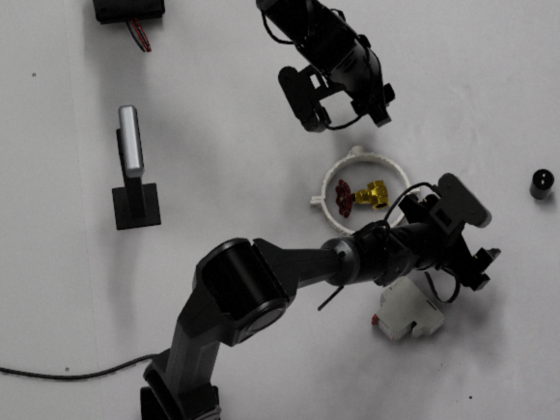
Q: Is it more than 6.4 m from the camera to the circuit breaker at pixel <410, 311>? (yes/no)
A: No
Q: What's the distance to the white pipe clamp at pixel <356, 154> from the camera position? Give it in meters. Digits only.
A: 3.0
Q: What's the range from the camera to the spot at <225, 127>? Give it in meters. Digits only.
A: 3.0
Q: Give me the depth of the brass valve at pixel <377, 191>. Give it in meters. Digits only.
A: 2.9
